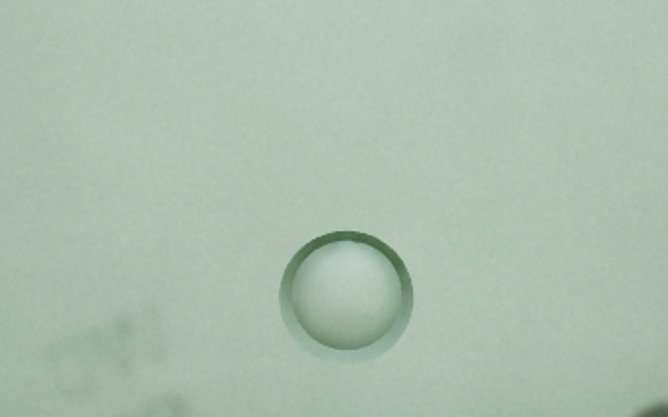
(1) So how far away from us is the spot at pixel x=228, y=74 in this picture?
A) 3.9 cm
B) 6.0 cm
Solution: B
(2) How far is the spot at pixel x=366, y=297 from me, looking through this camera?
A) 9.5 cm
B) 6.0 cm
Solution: B
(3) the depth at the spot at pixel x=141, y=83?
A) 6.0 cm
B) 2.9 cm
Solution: A
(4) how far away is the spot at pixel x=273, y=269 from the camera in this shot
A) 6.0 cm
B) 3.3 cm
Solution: A
